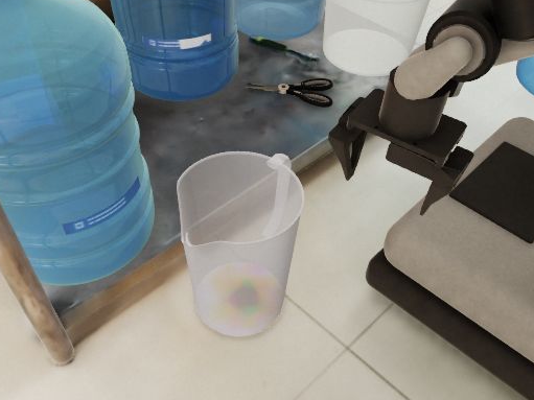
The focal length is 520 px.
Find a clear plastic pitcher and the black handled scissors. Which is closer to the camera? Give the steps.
Clear plastic pitcher: at (223, 220), depth ≈ 89.2 cm
Black handled scissors: at (296, 91), depth ≈ 118.5 cm
Depths: 89.2 < 118.5
Answer: clear plastic pitcher
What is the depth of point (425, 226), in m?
0.812
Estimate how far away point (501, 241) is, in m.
0.799
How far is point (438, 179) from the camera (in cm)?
48.9
